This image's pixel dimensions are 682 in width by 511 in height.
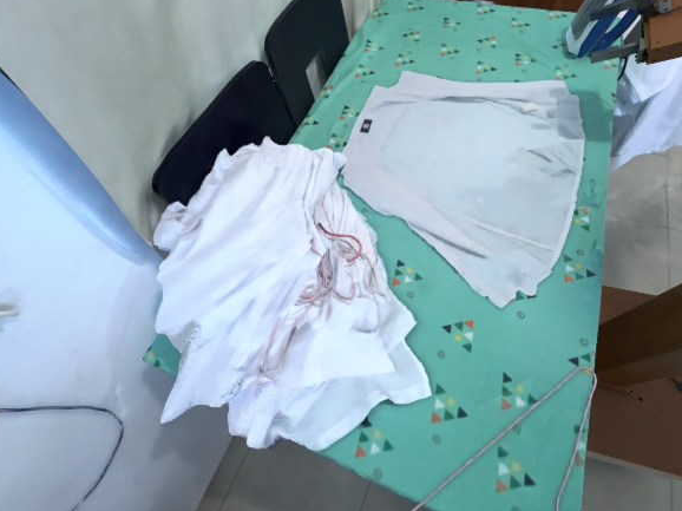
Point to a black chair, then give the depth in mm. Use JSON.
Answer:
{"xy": [305, 26], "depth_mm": 888}

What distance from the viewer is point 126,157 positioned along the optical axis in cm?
56.6

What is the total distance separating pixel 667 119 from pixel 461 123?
0.840m

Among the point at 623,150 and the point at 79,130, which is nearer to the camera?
the point at 79,130

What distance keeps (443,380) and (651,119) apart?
1217 mm

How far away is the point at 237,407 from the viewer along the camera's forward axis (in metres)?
0.576

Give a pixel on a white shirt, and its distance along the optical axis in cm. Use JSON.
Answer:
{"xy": [515, 148], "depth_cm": 81.4}

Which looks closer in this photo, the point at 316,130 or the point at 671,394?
the point at 316,130

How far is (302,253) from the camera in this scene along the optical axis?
0.543 meters

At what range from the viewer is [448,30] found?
3.541ft

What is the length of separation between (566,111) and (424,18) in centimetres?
60.3

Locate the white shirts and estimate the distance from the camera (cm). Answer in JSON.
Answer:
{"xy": [261, 248], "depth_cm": 56.5}

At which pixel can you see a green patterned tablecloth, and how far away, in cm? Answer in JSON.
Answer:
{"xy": [461, 326], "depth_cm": 63.2}

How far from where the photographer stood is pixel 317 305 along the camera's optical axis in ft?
1.848

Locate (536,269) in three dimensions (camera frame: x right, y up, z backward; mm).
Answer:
(395, -28, -663)

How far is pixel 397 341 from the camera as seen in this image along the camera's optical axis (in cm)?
61.5

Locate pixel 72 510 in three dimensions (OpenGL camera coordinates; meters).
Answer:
(-0.553, -0.525, -0.718)

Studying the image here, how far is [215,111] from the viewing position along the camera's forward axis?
70.1 cm

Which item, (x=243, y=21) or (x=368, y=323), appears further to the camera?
(x=243, y=21)

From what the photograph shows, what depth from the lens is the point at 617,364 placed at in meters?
0.890

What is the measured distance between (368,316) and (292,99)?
2.096 feet
